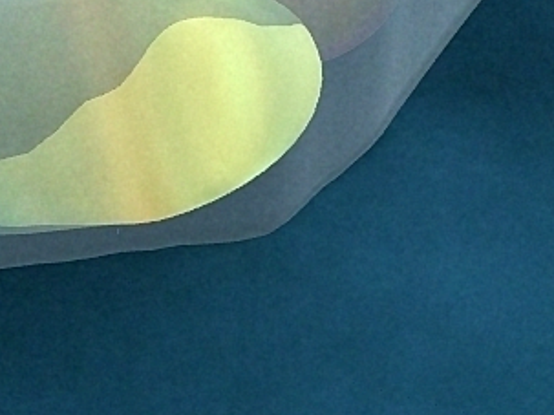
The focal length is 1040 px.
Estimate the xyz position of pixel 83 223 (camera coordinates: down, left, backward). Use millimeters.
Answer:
(3, 30, -160)

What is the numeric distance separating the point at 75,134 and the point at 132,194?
0.042 feet

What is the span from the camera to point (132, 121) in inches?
5.75

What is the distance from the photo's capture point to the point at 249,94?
0.141 metres

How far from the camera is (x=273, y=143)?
0.149 metres

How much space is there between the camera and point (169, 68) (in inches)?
5.54

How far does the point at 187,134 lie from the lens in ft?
0.473

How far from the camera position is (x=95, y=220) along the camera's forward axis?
0.159 meters

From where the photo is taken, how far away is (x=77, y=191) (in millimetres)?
153

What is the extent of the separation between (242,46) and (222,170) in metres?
0.019

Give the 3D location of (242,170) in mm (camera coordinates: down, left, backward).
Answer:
(-5, 5, -149)

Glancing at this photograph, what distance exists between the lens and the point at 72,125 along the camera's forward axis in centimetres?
14.7

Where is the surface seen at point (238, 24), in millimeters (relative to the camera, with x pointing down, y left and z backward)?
(-25, 5, -140)

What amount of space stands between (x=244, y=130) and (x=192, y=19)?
0.67 inches

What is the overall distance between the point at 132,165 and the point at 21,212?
20 millimetres

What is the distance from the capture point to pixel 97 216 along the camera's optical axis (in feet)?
0.518

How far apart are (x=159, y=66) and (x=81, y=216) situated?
3.0cm
